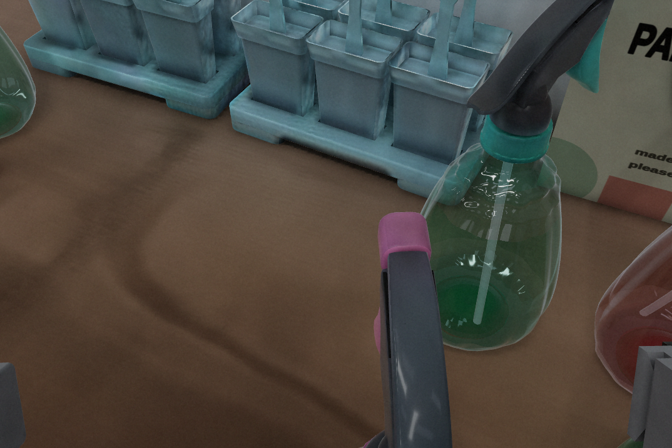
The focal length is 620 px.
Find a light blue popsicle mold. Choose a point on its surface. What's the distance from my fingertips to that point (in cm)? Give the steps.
Where the fingertips would meet: pixel (330, 394), depth ~ 7.8 cm
Light blue popsicle mold: pixel (71, 59), depth ~ 53.8 cm
Ahead = object depth - fingertip depth = 53.8 - 7.8 = 46.0 cm
Right of the fingertips ~ -22.4 cm
Down from the fingertips ~ -22.0 cm
Straight-line distance = sqrt(ahead**2 + right**2 + down**2) = sqrt(46.0**2 + (-22.4)**2 + (-22.0)**2) = 55.7 cm
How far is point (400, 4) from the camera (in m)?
0.455
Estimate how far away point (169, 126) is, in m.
0.514
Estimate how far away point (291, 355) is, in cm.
37.3
